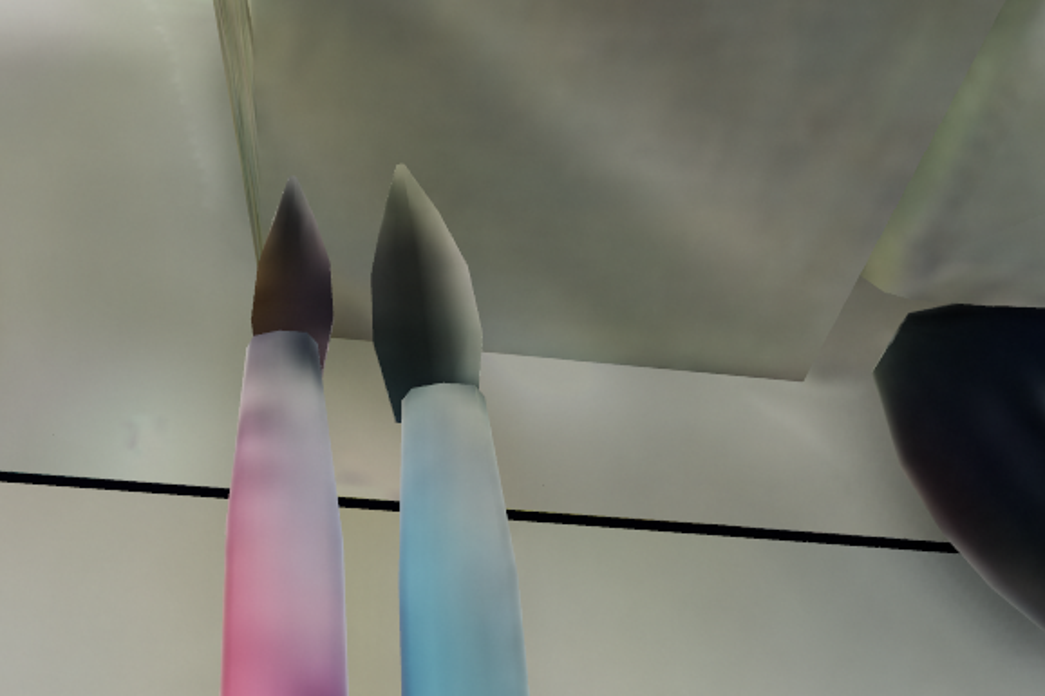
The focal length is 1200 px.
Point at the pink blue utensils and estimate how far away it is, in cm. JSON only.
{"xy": [463, 626], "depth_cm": 9.9}
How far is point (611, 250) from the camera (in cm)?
17.1
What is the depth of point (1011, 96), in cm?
14.6
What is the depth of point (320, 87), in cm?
15.4
